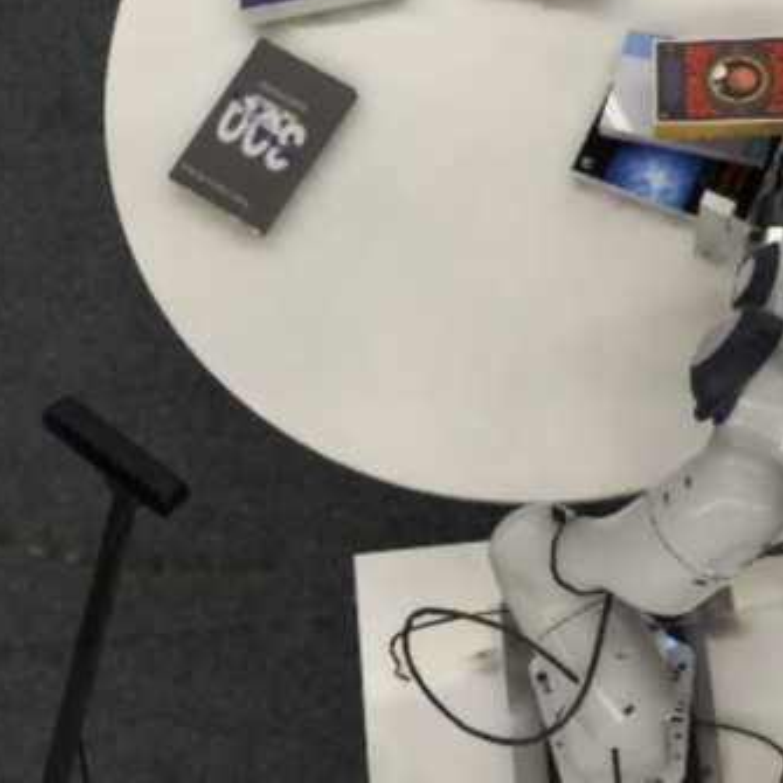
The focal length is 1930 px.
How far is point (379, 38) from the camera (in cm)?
263.2
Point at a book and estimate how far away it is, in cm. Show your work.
Location: (627, 174)
Endpoints: (587, 133), (764, 186)
Span in the image = sqrt((764 - 587)^2 + (186 - 133)^2) = 185 px
Real span: about 23.2 cm
Distance = focal length * real span / span in the image = 1930 * 23.2 / 185 = 242.0 cm
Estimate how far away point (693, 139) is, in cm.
243.1
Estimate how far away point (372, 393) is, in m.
2.471
